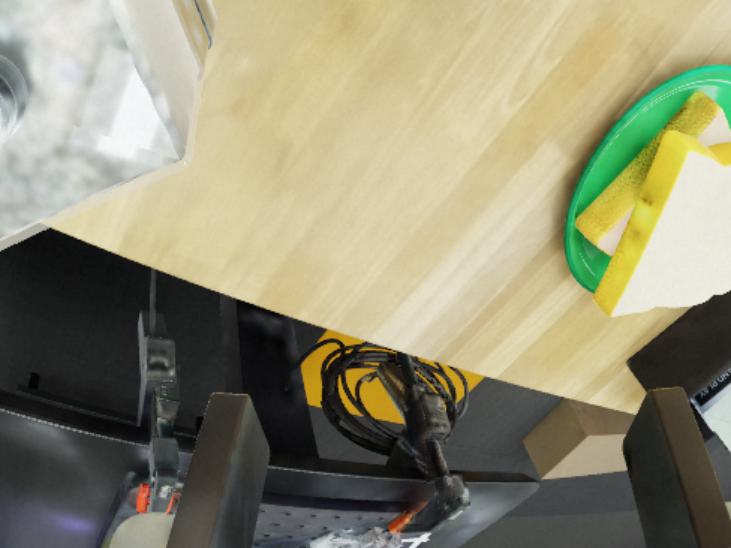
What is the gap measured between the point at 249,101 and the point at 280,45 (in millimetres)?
28

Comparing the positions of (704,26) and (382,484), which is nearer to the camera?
(704,26)

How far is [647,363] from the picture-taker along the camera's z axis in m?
0.424

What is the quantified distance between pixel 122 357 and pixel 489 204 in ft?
4.117

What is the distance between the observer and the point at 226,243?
0.268m

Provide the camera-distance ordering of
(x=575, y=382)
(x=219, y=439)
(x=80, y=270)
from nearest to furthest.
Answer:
1. (x=219, y=439)
2. (x=575, y=382)
3. (x=80, y=270)

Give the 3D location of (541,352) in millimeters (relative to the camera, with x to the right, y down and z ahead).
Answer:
(133, 61, 396)

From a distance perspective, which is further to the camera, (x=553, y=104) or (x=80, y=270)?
(x=80, y=270)

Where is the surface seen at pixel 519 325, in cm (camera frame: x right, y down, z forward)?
(10.6, 3.7, 36.6)

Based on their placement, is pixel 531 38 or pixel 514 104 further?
pixel 514 104

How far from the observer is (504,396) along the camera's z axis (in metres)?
1.815

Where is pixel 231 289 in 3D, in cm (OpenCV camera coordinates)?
(-7.3, 0.9, 28.9)

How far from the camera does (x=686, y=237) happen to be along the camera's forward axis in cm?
26.6

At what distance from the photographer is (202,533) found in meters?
0.077

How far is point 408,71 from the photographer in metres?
0.227

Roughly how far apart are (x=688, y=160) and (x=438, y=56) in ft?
0.436

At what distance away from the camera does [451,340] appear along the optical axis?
1.179 ft

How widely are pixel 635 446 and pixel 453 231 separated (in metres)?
0.207

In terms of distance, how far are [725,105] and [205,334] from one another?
123.7 cm

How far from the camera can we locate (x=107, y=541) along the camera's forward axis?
1.432 ft

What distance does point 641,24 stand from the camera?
0.756ft

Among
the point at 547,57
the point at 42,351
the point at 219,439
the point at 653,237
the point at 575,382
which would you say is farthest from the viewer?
the point at 42,351

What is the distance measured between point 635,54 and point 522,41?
0.231 ft
